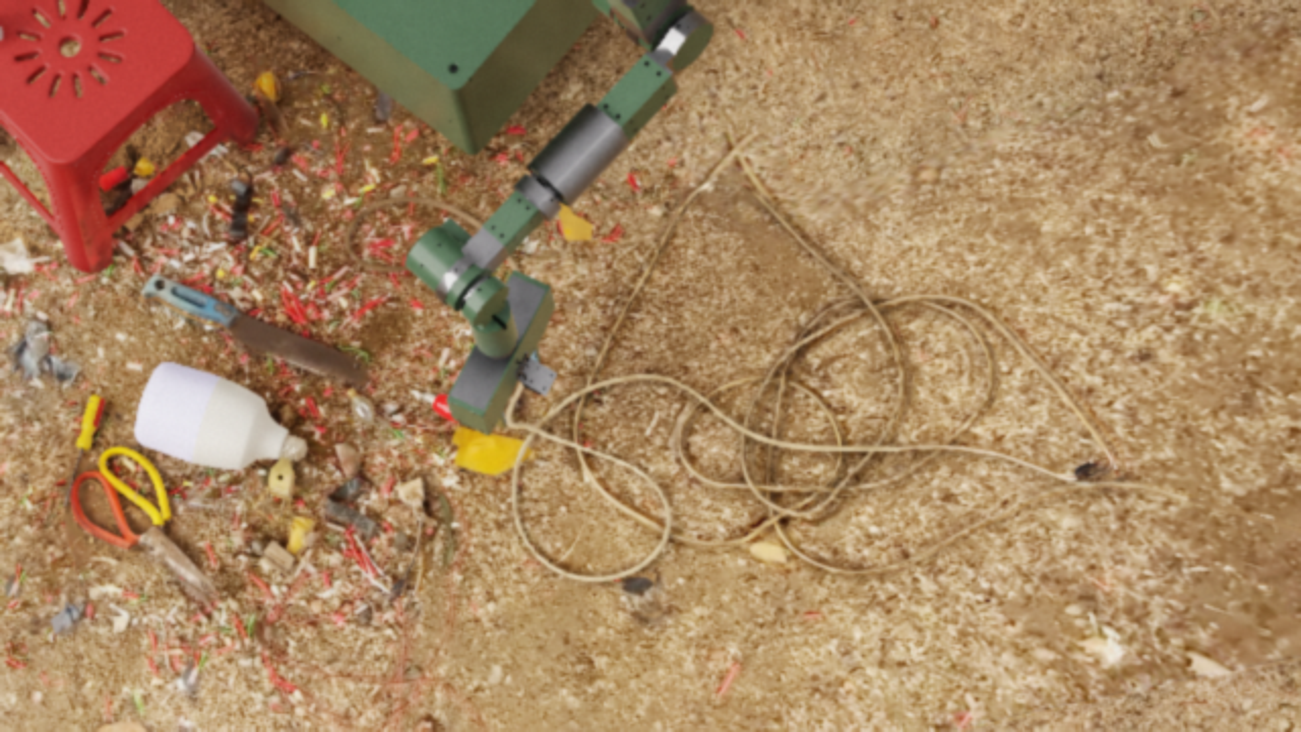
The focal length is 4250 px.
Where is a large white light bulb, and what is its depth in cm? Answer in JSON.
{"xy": [226, 440], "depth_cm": 444.6}
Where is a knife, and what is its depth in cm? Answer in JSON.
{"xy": [330, 358], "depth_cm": 454.5}
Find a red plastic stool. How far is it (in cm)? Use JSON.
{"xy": [92, 125], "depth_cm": 437.4}
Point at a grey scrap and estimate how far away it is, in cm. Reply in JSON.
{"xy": [62, 373], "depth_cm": 456.2}
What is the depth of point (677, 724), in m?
4.413
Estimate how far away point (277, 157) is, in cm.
462.4
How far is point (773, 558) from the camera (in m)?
4.453
